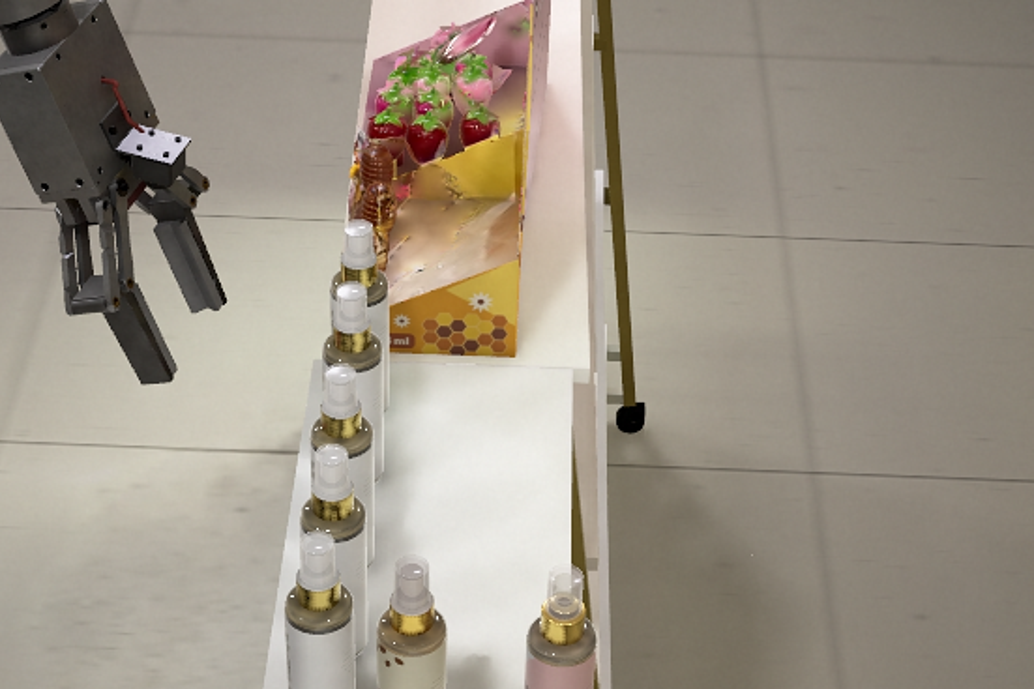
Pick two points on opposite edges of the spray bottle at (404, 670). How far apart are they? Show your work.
Real span ~ 4.1 cm
Edges: (376, 670), (445, 670)
Span in the image = 445 - 376 = 69 px
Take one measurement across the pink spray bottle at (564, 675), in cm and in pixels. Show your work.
Real span ~ 4.1 cm
Edges: (524, 673), (593, 678)
Span in the image = sqrt((593 - 524)**2 + (678 - 673)**2) = 69 px
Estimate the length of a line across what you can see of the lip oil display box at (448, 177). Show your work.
Real span ~ 10.2 cm
Edges: (402, 175), (526, 182)
Span in the image = sqrt((526 - 402)**2 + (182 - 175)**2) = 124 px
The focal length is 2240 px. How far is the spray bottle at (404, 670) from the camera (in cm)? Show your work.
Distance from the camera = focal length * real span / span in the image = 2240 * 4.1 / 69 = 133.1 cm
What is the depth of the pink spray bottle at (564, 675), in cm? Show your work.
Distance from the camera = focal length * real span / span in the image = 2240 * 4.1 / 69 = 133.1 cm
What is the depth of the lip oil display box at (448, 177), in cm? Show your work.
Distance from the camera = focal length * real span / span in the image = 2240 * 10.2 / 124 = 184.3 cm
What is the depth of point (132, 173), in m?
1.270
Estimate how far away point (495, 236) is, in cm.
181.8
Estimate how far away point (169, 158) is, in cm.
123.4
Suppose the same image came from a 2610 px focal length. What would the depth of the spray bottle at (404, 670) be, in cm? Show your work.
Distance from the camera = focal length * real span / span in the image = 2610 * 4.1 / 69 = 155.1 cm
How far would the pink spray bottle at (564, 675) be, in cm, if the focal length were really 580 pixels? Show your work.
Distance from the camera = focal length * real span / span in the image = 580 * 4.1 / 69 = 34.5 cm
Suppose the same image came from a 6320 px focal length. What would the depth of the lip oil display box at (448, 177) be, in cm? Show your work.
Distance from the camera = focal length * real span / span in the image = 6320 * 10.2 / 124 = 519.9 cm
